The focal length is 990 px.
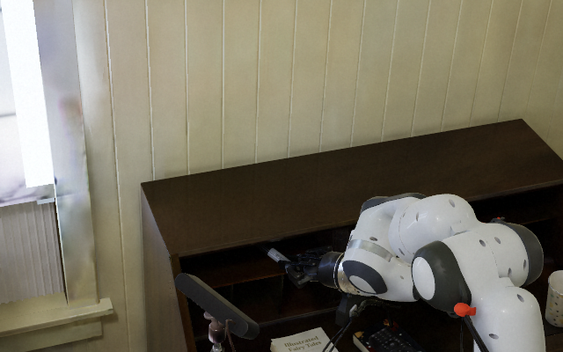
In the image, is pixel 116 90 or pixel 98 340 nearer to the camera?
pixel 116 90

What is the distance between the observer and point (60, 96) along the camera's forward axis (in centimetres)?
207.8

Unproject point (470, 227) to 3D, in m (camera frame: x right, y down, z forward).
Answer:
(0.305, 0.083, 1.600)

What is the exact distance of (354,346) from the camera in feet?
7.313

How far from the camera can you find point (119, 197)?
2.303 metres

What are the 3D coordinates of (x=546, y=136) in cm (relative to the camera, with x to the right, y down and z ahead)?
(71.8, -10.6, 267.6)

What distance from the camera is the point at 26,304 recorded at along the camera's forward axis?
2.434m

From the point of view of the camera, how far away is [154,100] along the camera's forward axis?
2.184 metres

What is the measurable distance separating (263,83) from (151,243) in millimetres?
445

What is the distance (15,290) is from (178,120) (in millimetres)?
615

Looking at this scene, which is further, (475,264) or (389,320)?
(389,320)

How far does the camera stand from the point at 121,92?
84.44 inches

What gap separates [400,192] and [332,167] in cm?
17.7

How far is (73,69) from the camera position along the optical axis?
2052mm

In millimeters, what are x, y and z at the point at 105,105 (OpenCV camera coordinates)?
(-383, -154, 2148)

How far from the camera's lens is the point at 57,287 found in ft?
8.082

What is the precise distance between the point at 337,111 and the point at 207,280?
0.525 meters

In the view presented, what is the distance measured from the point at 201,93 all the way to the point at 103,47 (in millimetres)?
258

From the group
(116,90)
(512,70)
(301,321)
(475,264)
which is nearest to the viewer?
(475,264)

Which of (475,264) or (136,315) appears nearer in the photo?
(475,264)

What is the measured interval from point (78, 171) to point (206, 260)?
348 millimetres

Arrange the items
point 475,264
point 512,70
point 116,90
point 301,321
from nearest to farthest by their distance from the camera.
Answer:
point 475,264 < point 116,90 < point 301,321 < point 512,70

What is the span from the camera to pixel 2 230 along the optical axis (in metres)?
2.304
